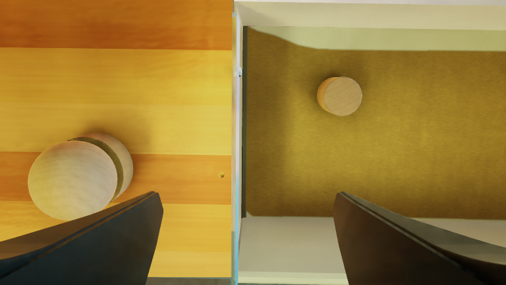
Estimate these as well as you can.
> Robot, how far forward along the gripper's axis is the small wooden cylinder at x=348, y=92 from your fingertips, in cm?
13.8 centimeters
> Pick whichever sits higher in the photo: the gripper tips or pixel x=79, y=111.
pixel x=79, y=111
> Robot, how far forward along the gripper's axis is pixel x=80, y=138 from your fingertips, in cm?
6.3 centimeters
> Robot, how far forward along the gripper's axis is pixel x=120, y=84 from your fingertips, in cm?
9.2 centimeters
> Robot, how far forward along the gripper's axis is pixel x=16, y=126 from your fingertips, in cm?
8.0 centimeters
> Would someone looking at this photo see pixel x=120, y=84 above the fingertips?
yep
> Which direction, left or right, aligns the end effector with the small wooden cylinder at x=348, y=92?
right
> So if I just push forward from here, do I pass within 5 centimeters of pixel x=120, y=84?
nope
